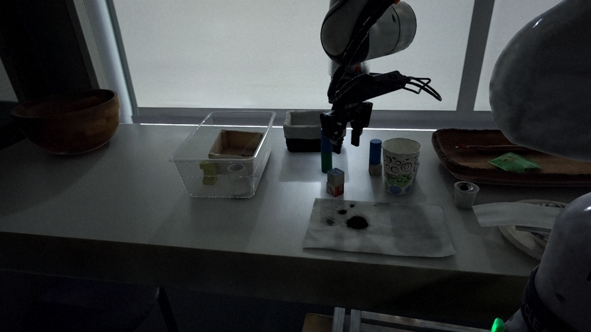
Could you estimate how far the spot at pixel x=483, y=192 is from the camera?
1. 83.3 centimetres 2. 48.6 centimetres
1. 83.3 centimetres
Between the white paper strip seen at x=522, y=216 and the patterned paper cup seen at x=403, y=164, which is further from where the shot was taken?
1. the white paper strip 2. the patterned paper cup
2. the patterned paper cup
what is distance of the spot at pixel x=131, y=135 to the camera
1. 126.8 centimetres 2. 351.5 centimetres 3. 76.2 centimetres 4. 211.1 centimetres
1. 126.8 centimetres
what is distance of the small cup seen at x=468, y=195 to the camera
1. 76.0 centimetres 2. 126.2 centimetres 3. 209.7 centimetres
1. 76.0 centimetres
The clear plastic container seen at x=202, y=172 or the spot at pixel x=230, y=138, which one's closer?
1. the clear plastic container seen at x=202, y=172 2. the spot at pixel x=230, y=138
1. the clear plastic container seen at x=202, y=172
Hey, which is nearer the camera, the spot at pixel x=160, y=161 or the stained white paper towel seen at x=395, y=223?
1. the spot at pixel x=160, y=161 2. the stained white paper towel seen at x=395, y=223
2. the stained white paper towel seen at x=395, y=223
